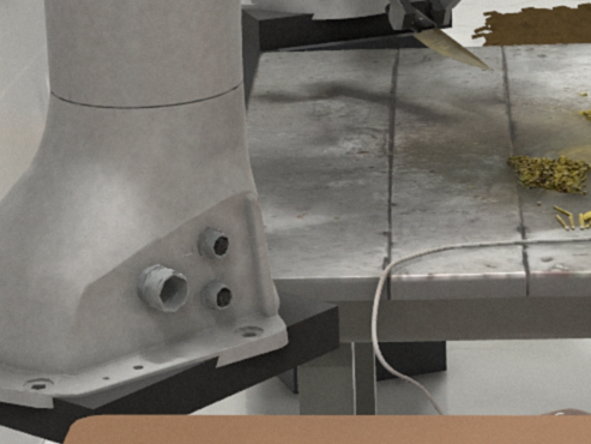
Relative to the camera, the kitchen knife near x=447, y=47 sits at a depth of 2.1 m.
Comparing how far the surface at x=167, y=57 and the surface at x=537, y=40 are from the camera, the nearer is the surface at x=167, y=57.
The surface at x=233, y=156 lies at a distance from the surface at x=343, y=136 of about 0.5 m.
